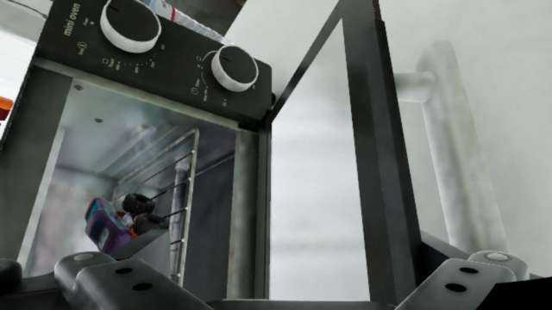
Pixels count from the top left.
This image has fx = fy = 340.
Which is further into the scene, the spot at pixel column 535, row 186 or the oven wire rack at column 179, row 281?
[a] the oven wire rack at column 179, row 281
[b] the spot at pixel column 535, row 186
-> a
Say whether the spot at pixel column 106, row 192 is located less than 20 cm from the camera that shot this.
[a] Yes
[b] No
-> b
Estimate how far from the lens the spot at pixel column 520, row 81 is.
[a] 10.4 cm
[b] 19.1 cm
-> b
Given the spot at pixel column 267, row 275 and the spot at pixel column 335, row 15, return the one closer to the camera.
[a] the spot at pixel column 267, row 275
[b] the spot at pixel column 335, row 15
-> b
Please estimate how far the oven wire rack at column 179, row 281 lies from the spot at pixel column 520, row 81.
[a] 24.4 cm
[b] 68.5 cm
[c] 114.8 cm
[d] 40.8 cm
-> a
